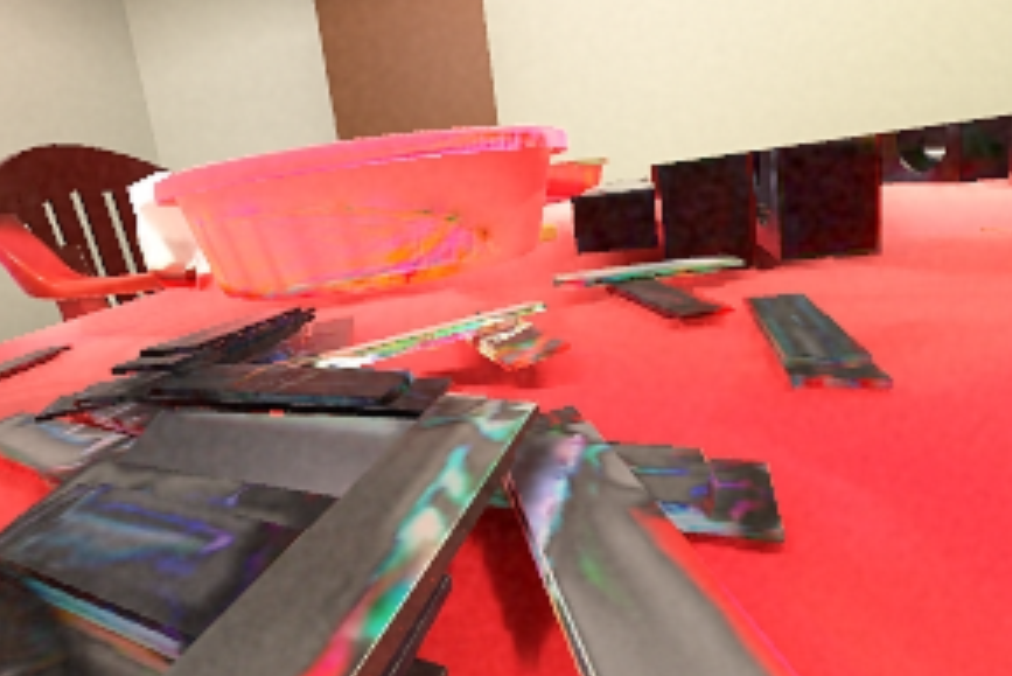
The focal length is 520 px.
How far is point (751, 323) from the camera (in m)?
0.091
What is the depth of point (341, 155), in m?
0.151
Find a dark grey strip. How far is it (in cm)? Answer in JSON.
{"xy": [817, 359], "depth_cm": 6.6}
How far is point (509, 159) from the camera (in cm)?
18.1
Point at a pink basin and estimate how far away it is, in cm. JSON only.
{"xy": [302, 201], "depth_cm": 16.2}
